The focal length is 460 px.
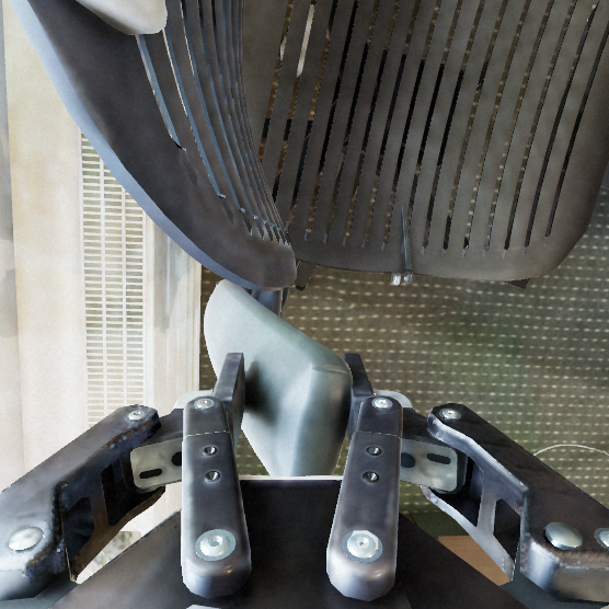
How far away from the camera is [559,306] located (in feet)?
3.568

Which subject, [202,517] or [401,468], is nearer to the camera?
[202,517]

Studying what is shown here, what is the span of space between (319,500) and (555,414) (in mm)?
1247

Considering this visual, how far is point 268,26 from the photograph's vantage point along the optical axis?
1.709 ft

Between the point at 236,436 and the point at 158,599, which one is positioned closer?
the point at 158,599

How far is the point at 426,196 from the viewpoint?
0.576 m

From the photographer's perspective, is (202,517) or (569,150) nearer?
(202,517)

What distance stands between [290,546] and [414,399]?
41.87 inches

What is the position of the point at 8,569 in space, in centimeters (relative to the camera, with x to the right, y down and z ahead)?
(-5.3, 4.8, 8.2)

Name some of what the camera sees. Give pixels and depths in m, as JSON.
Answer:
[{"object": "black chair", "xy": [249, 231], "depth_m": 0.233}]

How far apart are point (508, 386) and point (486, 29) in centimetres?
82.9

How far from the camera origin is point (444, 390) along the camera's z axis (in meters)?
1.108

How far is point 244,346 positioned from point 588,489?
1.350 metres

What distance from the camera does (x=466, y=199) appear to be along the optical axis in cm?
57.8

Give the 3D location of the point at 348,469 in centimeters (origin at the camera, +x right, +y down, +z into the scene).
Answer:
(1.0, 3.6, 10.1)

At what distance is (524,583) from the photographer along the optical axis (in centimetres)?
8.9

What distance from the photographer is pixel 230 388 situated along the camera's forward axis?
148mm

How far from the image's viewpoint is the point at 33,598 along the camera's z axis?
0.275 feet
